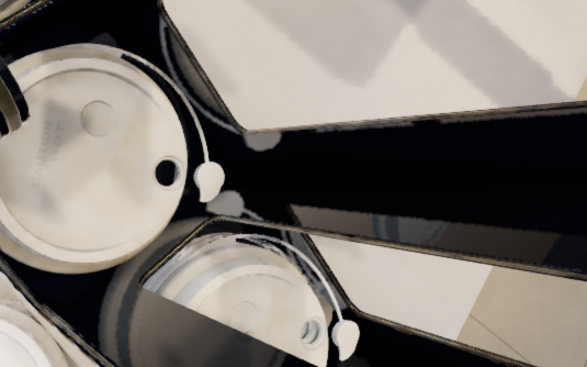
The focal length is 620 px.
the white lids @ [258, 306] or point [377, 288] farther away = point [377, 288]
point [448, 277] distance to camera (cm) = 36.0
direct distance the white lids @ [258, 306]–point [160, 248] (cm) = 4.8
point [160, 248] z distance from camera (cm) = 24.8
